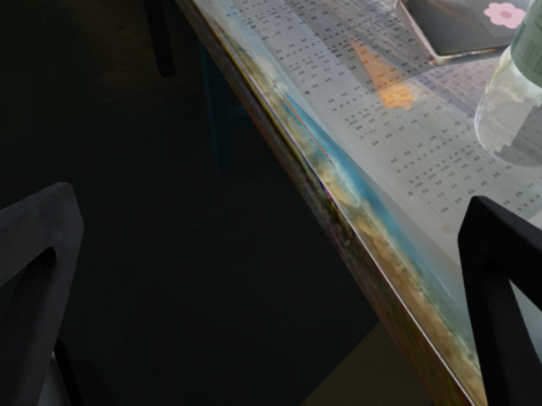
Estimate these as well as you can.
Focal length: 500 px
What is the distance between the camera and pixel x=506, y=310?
10.2 cm.
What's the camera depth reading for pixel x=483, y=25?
35.7 cm.
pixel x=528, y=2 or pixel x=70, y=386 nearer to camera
Pixel x=528, y=2.
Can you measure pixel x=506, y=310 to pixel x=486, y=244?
1.4 cm.
